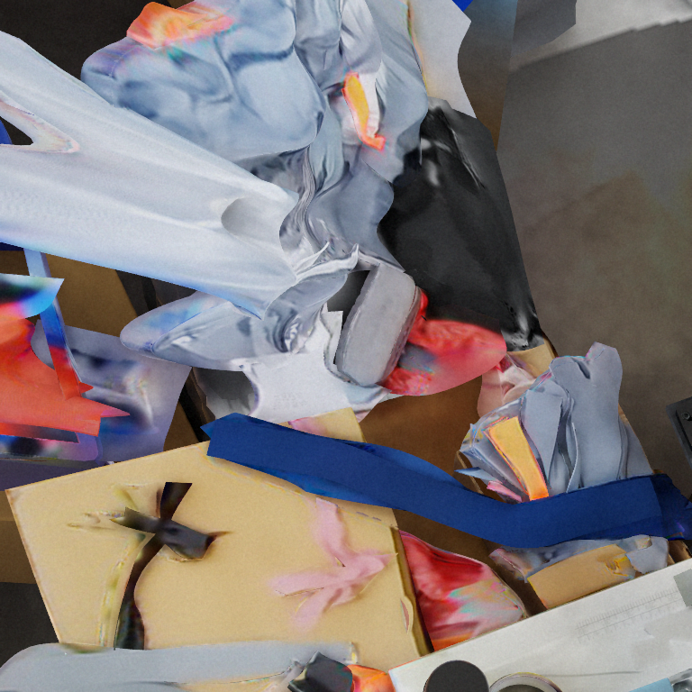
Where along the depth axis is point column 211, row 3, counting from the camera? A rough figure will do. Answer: It's 2.5 meters away.
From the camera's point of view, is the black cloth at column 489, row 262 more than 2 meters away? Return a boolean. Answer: true
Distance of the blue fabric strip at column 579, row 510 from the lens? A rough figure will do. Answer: 2.4 meters from the camera.
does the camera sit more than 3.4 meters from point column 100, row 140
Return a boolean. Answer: false
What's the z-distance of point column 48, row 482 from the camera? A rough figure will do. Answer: Around 2.4 meters.
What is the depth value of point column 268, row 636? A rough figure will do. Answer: It's about 2.3 meters away.
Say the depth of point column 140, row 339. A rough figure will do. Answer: 2.5 meters, roughly.
